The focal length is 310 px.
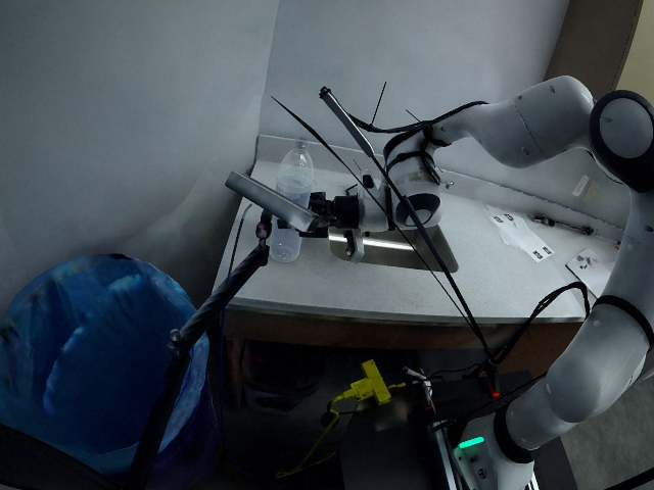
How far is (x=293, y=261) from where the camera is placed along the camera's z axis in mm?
717

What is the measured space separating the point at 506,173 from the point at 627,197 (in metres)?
1.033

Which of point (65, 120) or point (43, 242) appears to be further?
point (43, 242)

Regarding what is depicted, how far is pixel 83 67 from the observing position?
18.24 inches

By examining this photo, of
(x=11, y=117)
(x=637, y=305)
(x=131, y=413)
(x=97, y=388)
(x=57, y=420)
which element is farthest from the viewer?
(x=131, y=413)

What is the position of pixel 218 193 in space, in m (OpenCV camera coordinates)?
(-0.382, -0.181, 1.031)

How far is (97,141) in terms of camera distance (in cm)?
59.9

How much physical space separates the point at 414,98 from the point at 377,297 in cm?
69.4

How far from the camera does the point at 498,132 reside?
0.380m

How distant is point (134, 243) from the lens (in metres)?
0.861

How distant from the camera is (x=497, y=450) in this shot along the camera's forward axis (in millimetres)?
422

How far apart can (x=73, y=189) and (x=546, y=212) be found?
1.857 m

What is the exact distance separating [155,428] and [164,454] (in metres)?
0.270

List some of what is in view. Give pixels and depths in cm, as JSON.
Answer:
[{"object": "white paper sheet", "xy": [517, 226], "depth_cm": 113.3}, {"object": "clear water bottle", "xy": [292, 183], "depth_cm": 56.9}]

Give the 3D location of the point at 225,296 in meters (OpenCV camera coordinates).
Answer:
(-0.153, 0.078, 0.446)

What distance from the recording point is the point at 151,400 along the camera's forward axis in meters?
0.916

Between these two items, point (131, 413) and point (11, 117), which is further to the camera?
point (131, 413)

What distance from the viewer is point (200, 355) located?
1.704 ft
